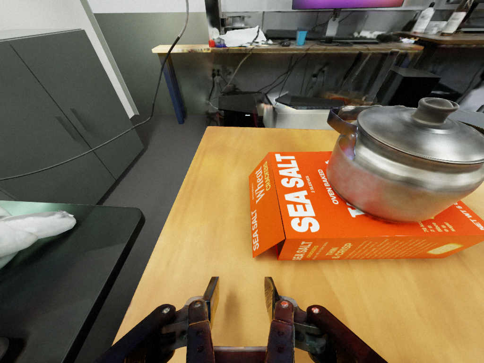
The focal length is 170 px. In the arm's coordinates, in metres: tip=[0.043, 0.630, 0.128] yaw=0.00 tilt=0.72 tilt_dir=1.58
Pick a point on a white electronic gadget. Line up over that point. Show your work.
White electronic gadget: pixel (14, 229)
Spot straight below the gripper: (242, 292)
Offset right in the image ~ -0.257 m
Offset up in the image ~ 0.055 m
Image right, in the arm's axes = (cos(yaw), sin(yaw)) = (cos(0.00), sin(0.00)) = (1.000, 0.000)
Image up, in the arm's axes = (-sin(yaw), cos(yaw)) = (0.000, 1.000)
Move = offset right * image right + offset up * image up = -0.257 * (1.000, 0.000) + 0.055 * (0.000, 1.000) = (-0.257, 0.055) m
New position = tip + move = (0.043, 0.630) + (-0.257, 0.055) = (-0.214, 0.685) m
Length of the move = sqrt((-0.257)**2 + 0.055**2) = 0.263 m
Lined up before the move (within 0.02 m)? 0.263 >= 0.02, so no
